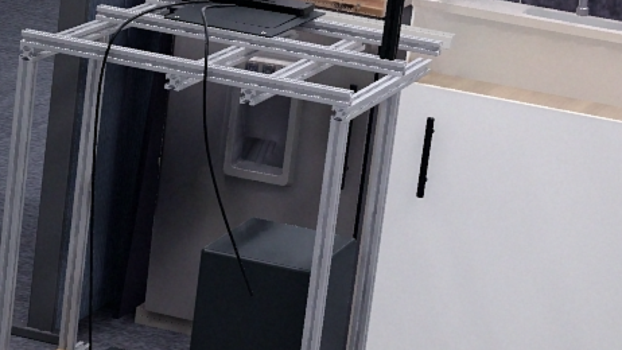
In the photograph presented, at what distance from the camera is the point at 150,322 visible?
3.961 metres

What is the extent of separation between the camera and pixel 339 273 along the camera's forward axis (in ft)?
10.748

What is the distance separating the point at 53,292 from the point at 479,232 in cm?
68.6

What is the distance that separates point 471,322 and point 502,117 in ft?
1.111

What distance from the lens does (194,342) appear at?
3.216 meters

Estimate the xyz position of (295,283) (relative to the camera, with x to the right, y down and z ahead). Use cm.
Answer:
(-2.0, 14.3, 315.4)

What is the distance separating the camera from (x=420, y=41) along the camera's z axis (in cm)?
347.5

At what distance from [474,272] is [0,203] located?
1.163 m

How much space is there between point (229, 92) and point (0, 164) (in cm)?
115.9

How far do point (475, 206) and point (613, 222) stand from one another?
0.221 m

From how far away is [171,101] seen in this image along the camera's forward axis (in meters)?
3.857

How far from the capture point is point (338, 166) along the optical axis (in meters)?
3.071

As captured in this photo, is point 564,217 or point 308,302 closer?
point 308,302

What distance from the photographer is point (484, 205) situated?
12.363ft

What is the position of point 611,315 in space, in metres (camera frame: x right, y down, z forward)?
(0.473, 0.221, 3.739)

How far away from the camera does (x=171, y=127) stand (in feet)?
12.681

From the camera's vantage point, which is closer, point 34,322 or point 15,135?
point 15,135

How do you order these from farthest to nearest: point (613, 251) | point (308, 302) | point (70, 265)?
point (613, 251), point (70, 265), point (308, 302)

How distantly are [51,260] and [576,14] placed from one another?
0.938 m

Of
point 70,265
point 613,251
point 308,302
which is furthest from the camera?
point 613,251

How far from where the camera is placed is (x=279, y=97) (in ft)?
12.559

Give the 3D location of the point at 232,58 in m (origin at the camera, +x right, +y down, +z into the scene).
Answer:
(-0.110, -0.163, 3.325)

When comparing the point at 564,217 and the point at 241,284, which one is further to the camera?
the point at 564,217
